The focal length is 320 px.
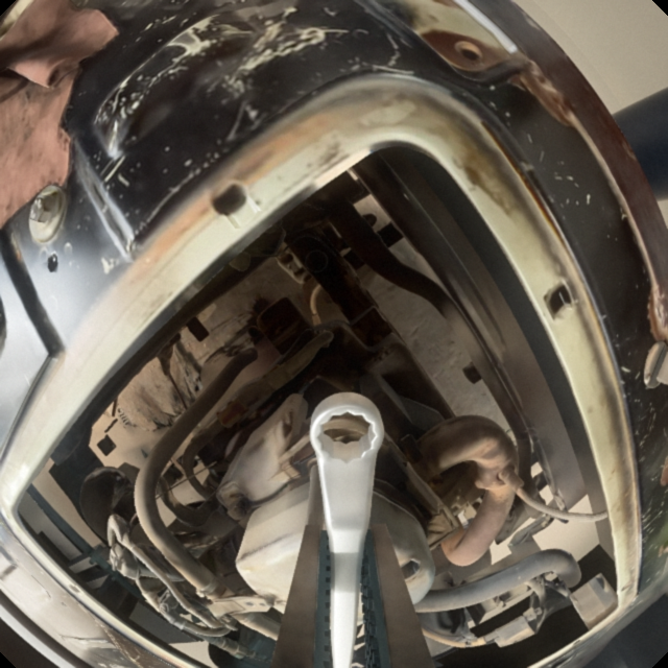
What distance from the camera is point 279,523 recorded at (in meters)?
0.232

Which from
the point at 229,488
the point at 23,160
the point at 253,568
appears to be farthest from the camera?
the point at 229,488

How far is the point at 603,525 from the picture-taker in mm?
413

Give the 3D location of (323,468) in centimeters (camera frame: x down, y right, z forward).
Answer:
(3.5, -0.3, 7.7)

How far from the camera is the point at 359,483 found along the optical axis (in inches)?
2.96

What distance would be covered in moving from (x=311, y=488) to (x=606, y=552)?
0.856 meters

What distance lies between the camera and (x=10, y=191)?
104 mm

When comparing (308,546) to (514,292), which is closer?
(308,546)

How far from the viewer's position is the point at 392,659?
0.129 feet

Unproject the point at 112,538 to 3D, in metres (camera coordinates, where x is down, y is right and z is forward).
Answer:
(0.200, -0.217, 0.212)

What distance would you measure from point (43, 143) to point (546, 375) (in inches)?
22.68

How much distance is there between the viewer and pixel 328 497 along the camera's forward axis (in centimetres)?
7.3

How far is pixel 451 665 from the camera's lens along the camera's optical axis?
454mm

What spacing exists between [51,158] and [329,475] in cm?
20.0

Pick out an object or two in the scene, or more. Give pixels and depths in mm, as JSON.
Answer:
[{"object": "silver ring wrench", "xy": [335, 460], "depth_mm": 78}]

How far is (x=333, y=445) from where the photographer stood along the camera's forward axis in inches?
3.29

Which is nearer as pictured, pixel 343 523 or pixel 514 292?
pixel 343 523

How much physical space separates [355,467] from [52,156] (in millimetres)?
203
